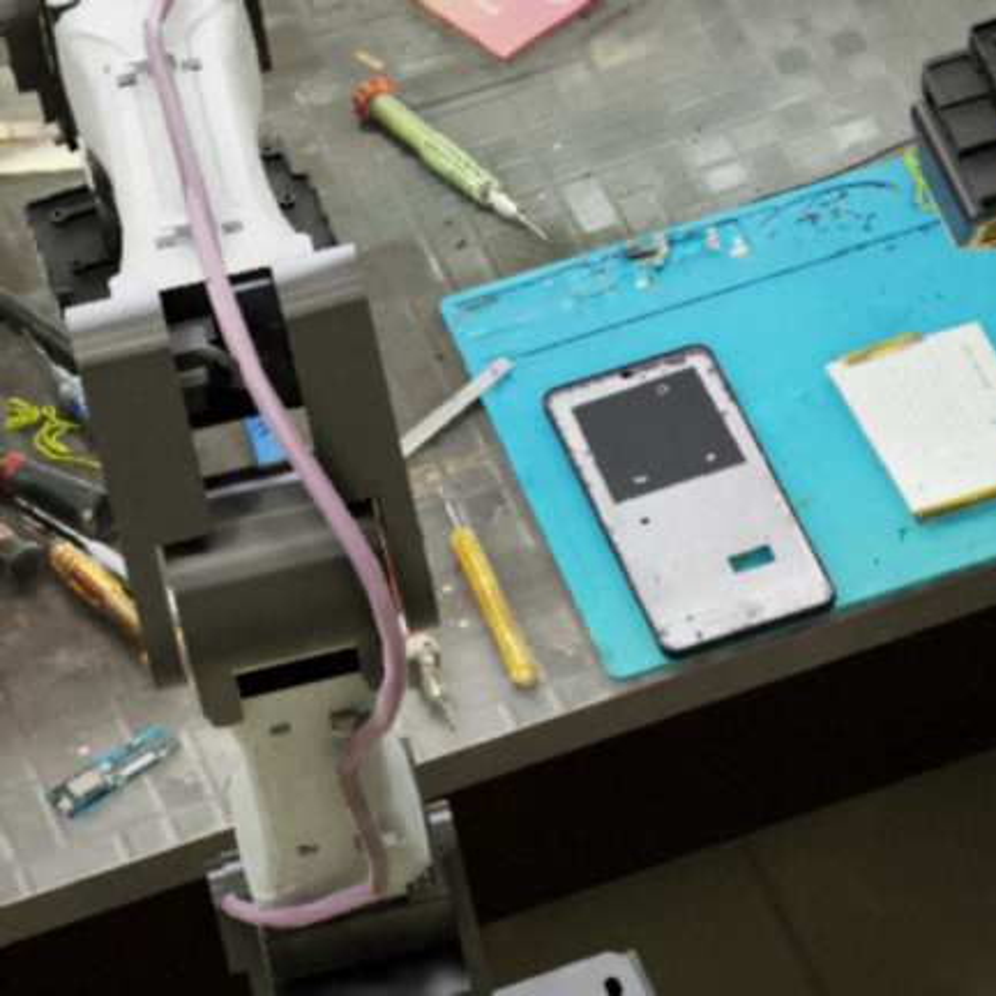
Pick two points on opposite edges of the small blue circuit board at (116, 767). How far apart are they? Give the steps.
True span ≈ 5.4 cm
Endpoints: (57, 807), (169, 733)
Apparent span = √((169 - 57)² + (807 - 733)²) = 134 px
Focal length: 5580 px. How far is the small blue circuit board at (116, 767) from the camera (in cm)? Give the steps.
Distance = focal length · true span / apparent span = 5580 · 5.4 / 134 = 224.9 cm
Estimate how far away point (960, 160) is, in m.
2.167
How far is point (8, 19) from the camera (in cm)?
186.7
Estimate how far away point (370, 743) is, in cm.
176.7
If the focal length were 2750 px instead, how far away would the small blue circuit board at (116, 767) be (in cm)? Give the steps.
Distance = focal length · true span / apparent span = 2750 · 5.4 / 134 = 110.8 cm
